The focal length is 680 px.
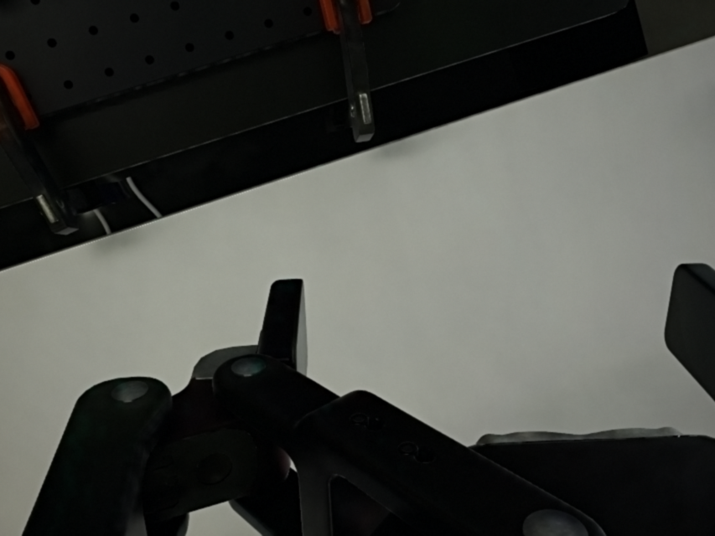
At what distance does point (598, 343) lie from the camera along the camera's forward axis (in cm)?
52.0

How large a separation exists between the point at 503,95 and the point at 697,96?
2.801ft

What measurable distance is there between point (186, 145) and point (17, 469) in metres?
0.257

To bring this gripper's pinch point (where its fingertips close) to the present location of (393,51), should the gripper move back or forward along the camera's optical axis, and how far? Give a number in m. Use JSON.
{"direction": "forward", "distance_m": 0.279}

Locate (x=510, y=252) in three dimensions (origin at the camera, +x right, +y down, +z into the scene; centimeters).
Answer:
(11.2, -1.1, 49.9)

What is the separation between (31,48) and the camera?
1.351 feet

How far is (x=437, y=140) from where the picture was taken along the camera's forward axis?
47.8 centimetres

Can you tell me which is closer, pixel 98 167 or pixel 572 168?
pixel 98 167

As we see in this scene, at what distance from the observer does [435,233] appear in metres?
0.489

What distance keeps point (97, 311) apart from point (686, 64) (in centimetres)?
45.2

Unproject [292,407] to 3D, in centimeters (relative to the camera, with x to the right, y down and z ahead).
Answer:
(-0.9, 2.0, 10.1)

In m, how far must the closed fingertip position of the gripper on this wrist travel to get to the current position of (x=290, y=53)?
0.315

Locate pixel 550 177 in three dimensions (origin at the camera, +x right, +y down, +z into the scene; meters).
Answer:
(0.140, -0.066, 0.493)

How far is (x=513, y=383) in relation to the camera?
0.517 m

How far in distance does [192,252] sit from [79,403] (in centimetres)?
37.5

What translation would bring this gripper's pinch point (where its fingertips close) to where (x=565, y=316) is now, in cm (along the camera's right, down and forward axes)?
(12.6, 3.2, 34.1)

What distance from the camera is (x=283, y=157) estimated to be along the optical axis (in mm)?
1292

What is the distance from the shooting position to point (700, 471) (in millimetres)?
89

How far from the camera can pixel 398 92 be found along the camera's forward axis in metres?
1.298

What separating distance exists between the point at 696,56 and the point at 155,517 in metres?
0.510

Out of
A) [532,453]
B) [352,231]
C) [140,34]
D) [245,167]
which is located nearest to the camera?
[532,453]

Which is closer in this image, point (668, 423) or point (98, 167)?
point (98, 167)

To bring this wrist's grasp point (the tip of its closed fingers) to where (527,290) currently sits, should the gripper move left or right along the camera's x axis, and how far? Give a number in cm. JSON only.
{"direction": "right", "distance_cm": 9.6}

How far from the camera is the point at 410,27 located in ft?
1.473

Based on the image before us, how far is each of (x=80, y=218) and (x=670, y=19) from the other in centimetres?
103.8

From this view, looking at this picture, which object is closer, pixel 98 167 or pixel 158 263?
pixel 98 167

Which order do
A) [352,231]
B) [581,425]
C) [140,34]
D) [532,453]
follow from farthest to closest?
1. [581,425]
2. [352,231]
3. [140,34]
4. [532,453]
